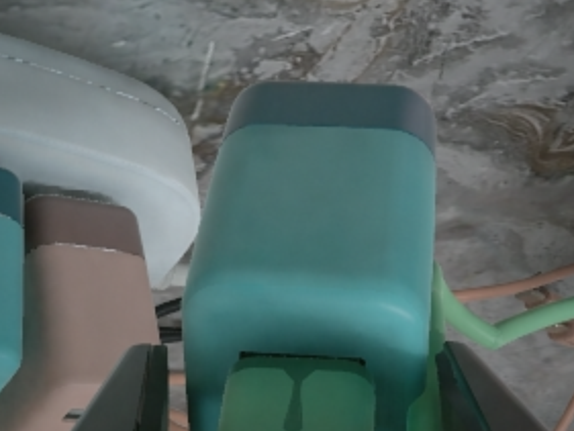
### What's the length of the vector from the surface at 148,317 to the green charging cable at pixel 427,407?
13.5 cm

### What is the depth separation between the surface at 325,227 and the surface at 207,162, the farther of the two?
19.1 cm

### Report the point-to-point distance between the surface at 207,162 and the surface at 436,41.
6.5 cm

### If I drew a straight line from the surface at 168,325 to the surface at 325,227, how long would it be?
25.7 cm

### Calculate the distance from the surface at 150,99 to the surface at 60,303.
6.0 cm

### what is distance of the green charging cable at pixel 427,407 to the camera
13.7 cm

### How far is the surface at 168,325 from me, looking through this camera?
39.3 cm

